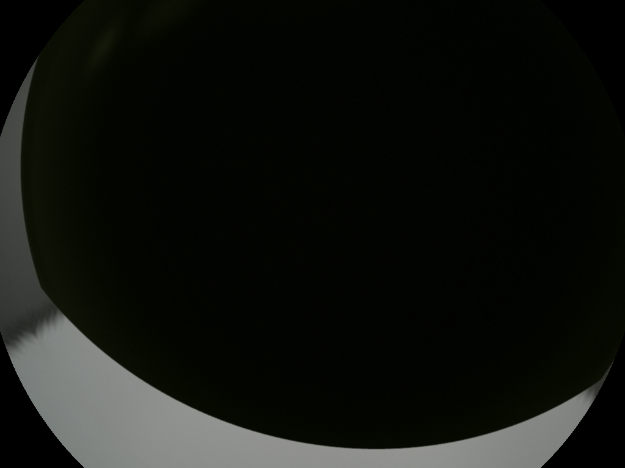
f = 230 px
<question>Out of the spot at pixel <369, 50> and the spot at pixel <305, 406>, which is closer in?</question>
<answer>spot at pixel <369, 50></answer>
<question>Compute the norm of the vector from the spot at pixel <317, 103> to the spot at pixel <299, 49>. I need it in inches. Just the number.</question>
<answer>5.0</answer>
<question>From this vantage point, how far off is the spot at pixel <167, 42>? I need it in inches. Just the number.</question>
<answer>13.6</answer>
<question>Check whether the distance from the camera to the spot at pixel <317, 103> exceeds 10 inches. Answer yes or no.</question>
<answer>Yes</answer>
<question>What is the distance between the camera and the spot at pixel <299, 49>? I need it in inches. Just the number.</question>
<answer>12.8</answer>
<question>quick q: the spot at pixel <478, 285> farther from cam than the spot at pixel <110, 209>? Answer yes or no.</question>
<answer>No</answer>
